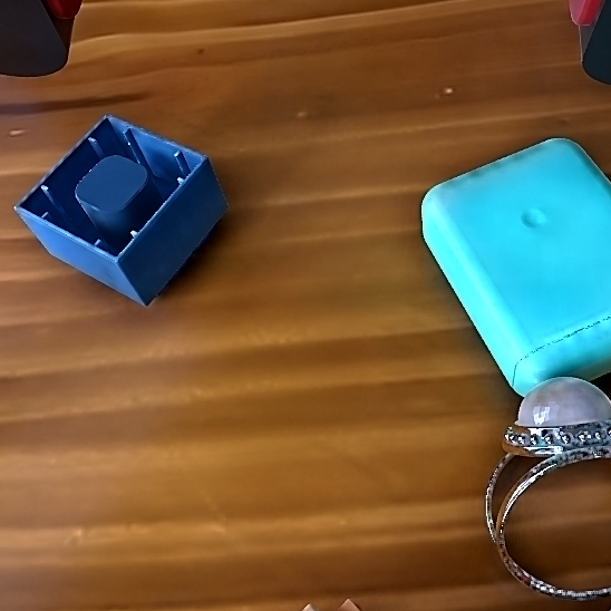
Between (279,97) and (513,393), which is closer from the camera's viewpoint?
(513,393)

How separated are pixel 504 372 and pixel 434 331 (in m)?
0.019

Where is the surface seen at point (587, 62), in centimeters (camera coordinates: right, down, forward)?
(5.5, -4.7, 14.1)

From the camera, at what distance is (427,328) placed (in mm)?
166

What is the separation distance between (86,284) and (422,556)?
3.95 inches

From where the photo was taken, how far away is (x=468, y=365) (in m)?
0.160

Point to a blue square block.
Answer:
(110, 231)

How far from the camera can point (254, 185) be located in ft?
0.636

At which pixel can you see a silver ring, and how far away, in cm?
(559,420), 12.8 cm

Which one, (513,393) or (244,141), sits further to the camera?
(244,141)

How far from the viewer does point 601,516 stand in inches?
5.56

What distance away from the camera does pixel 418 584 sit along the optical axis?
141mm

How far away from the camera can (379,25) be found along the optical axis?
8.54 inches

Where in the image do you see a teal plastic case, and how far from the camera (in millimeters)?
(552, 277), 146 millimeters

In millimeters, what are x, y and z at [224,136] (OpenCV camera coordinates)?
(-22, -46, 204)

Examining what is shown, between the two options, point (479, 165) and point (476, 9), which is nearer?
point (479, 165)

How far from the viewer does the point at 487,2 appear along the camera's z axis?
21.4cm

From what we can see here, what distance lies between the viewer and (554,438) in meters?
0.126

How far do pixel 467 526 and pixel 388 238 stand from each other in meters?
0.068

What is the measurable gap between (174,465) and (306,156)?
0.084 metres
